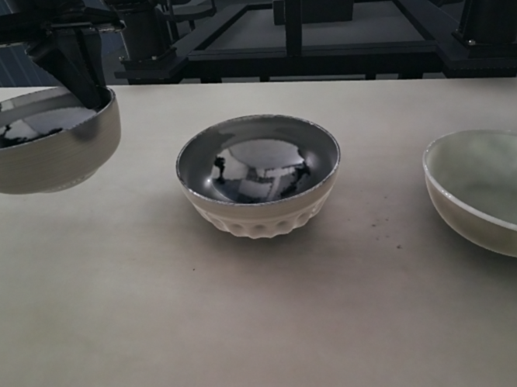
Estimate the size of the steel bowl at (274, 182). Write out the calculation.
Real size ≈ 12.1 cm
Edges: (178, 180), (338, 172)
Apparent size = sqrt((338 - 178)^2 + (180 - 172)^2) = 160 px
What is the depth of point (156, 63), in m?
0.60
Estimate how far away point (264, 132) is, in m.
0.33
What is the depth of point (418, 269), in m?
0.23
